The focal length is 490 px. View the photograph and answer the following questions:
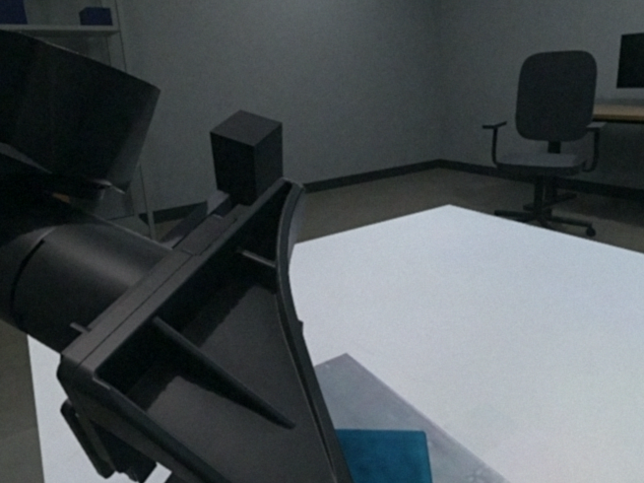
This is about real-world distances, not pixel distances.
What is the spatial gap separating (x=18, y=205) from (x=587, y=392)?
0.440 metres

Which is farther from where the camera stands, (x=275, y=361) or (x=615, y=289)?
(x=615, y=289)

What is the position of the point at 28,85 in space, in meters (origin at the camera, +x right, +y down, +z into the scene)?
(-0.117, -0.063, 0.193)

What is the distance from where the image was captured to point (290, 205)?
17.7 cm

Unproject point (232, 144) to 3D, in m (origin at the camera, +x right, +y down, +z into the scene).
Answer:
(-0.042, -0.046, 0.226)

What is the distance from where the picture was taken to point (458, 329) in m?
0.533

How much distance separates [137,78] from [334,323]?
0.403m

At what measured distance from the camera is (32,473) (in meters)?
1.430

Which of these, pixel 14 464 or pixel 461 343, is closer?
pixel 461 343

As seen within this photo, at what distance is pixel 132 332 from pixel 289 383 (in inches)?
1.82

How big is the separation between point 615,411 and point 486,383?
10.1 centimetres

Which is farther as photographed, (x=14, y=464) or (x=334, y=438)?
(x=14, y=464)

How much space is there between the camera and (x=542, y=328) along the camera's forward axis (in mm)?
524

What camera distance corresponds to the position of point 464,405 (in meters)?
0.417

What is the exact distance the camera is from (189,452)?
123 millimetres

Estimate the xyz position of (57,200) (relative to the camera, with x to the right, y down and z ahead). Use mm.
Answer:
(-120, -19, 223)

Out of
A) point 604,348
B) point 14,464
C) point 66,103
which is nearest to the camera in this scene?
point 66,103

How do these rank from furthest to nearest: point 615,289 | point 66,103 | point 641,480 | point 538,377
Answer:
1. point 615,289
2. point 538,377
3. point 641,480
4. point 66,103

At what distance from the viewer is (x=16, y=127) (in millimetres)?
195

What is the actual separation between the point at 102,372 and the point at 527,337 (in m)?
0.472

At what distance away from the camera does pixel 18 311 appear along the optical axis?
196 mm

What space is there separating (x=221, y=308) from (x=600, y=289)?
0.584m

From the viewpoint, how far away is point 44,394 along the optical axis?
469mm
